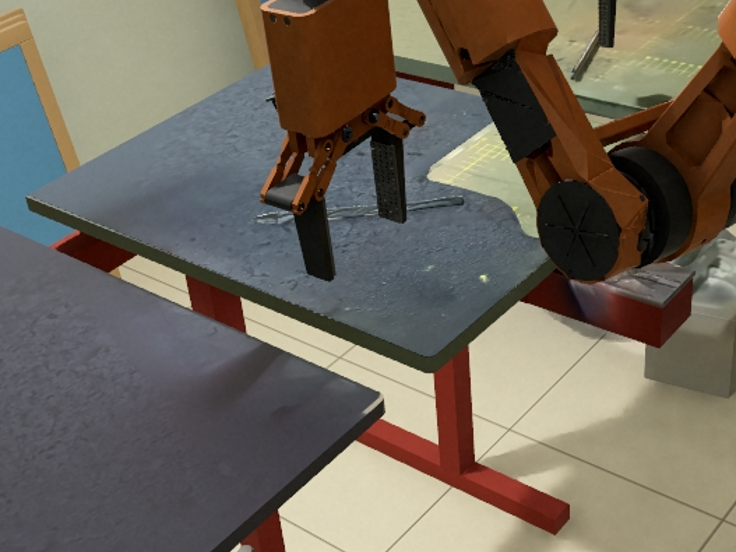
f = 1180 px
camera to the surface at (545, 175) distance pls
about 0.63 m

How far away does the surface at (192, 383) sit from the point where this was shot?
about 0.88 m

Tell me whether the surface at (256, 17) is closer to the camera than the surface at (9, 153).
no

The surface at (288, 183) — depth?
about 0.75 m

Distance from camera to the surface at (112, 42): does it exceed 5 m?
no

